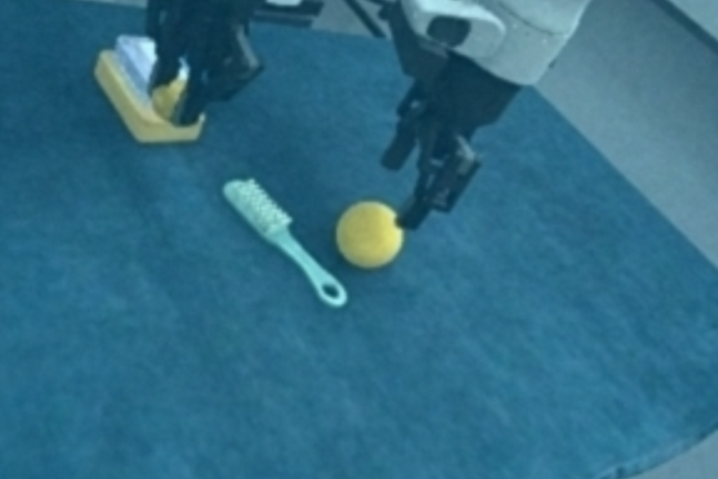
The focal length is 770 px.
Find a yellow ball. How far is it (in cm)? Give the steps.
Pixel: (365, 233)
Endpoints: (368, 202), (368, 266)
Apparent size = 266 - 202 = 64 px
Actual size ≈ 6.2 cm
Depth = focal length × actual size / apparent size = 770 × 6.2 / 64 = 74.6 cm
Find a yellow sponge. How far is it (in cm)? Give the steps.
Pixel: (145, 120)
Endpoints: (95, 73), (186, 139)
Apparent size = √((186 - 95)² + (139 - 73)²) = 112 px
Actual size ≈ 11.7 cm
Depth = focal length × actual size / apparent size = 770 × 11.7 / 112 = 80.4 cm
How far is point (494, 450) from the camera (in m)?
0.677
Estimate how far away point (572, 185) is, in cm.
113.6
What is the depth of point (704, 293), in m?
1.086
